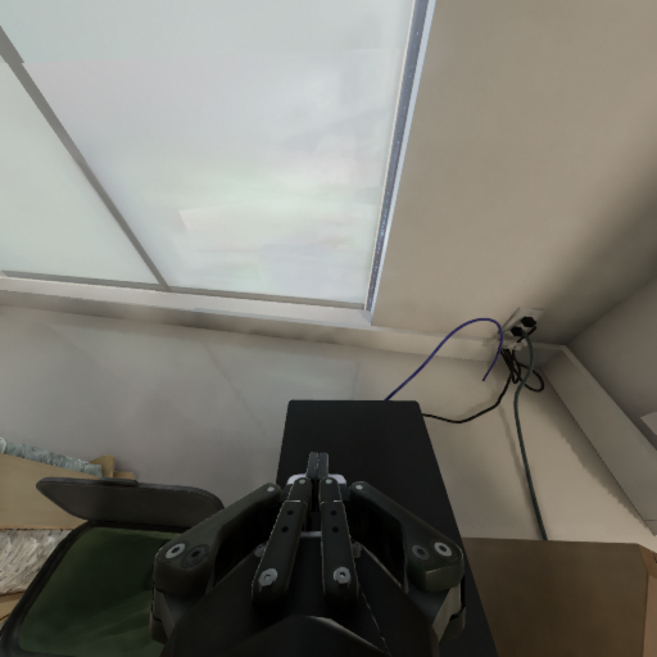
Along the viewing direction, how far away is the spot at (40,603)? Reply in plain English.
Seen from the camera, the spot at (40,603) lies at a depth of 25.9 cm.
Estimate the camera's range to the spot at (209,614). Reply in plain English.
Along the camera's viewing axis, the spot at (209,614) is 6.7 cm out.
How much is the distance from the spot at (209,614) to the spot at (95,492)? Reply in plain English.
The real-world distance between the spot at (209,614) and the spot at (95,492) is approximately 33.1 cm.
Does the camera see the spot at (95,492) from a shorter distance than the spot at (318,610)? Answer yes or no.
no
